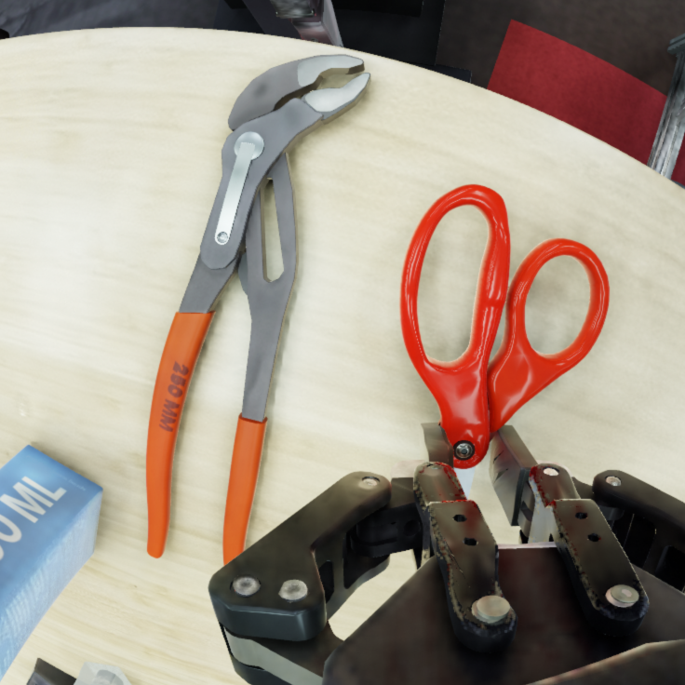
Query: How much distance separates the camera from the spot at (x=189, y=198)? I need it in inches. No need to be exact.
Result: 7 in.
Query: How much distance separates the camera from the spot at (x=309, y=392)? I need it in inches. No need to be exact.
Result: 7 in.
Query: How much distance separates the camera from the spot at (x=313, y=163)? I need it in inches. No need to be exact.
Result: 7 in.
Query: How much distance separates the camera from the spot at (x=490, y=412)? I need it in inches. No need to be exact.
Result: 6 in.
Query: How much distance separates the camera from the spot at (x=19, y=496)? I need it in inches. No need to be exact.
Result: 7 in.
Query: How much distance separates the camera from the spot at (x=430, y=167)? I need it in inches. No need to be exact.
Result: 6 in.
